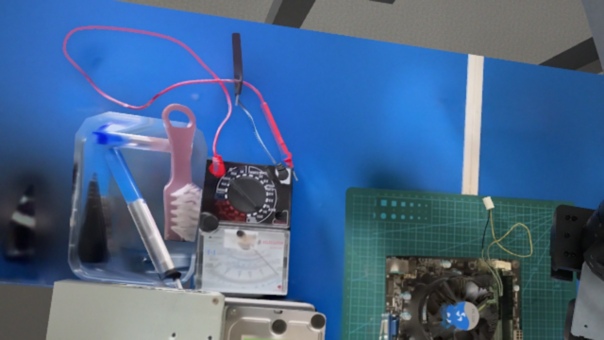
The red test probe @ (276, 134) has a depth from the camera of 0.77 m.
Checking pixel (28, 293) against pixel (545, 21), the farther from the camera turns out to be pixel (545, 21).
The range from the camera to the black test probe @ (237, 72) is 0.77 m.
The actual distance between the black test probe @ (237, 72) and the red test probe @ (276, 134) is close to 0.08 m.
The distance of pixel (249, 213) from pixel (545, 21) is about 1.25 m.
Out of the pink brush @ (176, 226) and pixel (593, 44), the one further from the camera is pixel (593, 44).
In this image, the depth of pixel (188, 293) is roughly 0.60 m.
